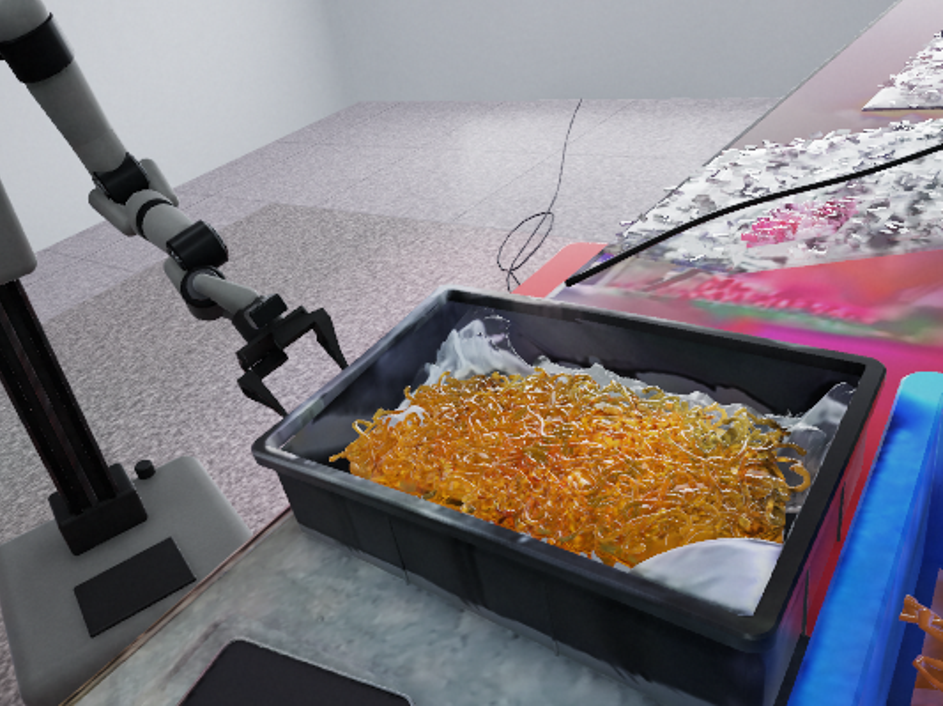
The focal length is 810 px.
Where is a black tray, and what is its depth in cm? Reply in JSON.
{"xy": [492, 572], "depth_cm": 55.0}
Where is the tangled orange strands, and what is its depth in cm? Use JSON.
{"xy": [703, 531], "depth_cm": 55.5}
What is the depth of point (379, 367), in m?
0.777
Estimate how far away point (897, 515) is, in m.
0.413
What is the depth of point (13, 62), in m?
1.098
